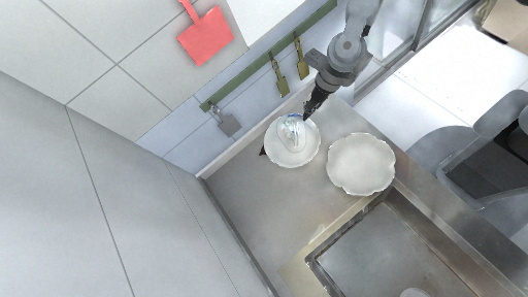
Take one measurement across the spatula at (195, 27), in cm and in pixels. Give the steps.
Real span: about 11.0 cm
Opposite edges: (178, 41), (220, 9)
Span in the image = sqrt((220 - 178)^2 + (41 - 9)^2) = 53 px
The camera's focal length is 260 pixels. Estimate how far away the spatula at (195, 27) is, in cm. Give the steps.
Depth = focal length * real span / span in the image = 260 * 11.0 / 53 = 54.0 cm
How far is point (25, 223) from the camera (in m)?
0.265
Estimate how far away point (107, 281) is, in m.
0.301
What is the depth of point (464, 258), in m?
0.709
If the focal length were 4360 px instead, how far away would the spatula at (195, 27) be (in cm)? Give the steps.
Depth = focal length * real span / span in the image = 4360 * 11.0 / 53 = 904.9 cm
